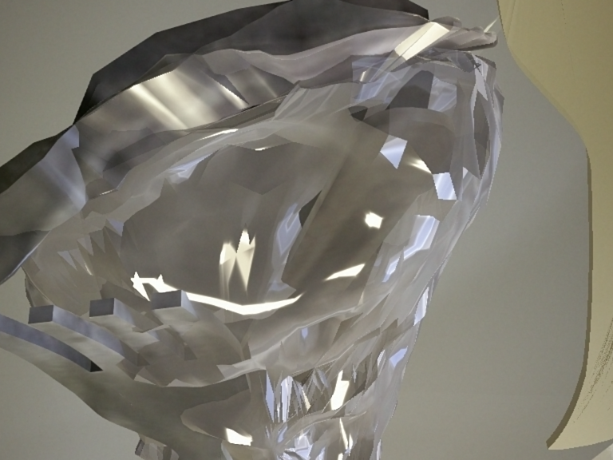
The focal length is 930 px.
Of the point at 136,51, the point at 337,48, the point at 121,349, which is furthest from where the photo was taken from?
the point at 121,349

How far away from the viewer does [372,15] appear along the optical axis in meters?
0.074

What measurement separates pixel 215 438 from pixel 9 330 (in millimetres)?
58

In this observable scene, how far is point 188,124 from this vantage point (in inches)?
3.26

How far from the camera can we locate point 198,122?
3.26 inches

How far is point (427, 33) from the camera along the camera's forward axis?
7.7 centimetres

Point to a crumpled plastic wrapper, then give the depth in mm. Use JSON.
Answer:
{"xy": [220, 149], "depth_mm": 88}

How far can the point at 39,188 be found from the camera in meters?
0.079

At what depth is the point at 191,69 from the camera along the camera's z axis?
3.05 inches

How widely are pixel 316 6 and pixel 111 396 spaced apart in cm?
7.5

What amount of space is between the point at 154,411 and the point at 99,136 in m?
0.067

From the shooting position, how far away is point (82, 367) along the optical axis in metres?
0.119

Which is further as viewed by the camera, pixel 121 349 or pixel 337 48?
pixel 121 349

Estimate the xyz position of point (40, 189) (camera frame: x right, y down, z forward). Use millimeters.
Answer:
(-23, -3, 79)

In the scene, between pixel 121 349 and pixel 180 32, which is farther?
pixel 121 349

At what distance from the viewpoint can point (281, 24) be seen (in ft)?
0.251

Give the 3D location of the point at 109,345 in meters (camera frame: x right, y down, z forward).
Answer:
(-0.023, 0.014, 0.110)
